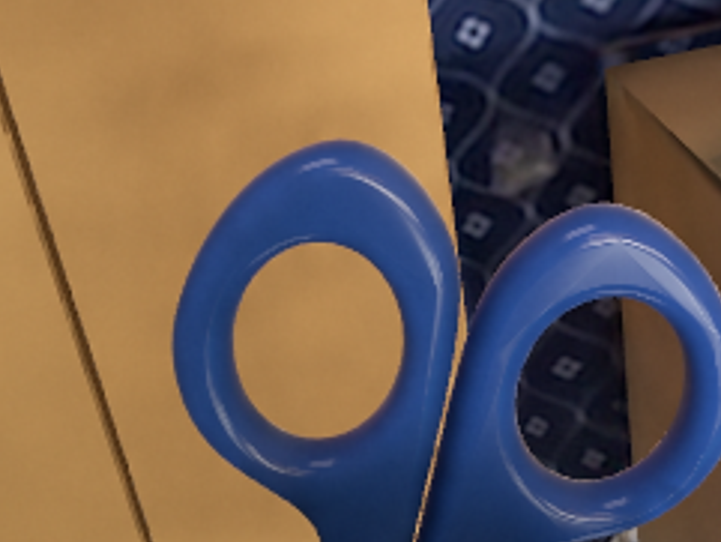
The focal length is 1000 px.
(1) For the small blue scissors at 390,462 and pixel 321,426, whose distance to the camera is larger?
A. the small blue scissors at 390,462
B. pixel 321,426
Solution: B
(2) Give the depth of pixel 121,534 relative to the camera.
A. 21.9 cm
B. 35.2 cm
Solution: A
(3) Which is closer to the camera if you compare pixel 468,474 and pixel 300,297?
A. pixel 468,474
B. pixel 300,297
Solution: A
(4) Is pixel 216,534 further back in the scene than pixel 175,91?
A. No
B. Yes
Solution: B
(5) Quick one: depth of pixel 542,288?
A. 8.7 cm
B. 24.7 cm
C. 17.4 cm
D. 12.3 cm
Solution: A
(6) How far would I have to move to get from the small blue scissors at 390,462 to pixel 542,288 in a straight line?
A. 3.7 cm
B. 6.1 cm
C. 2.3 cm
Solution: C
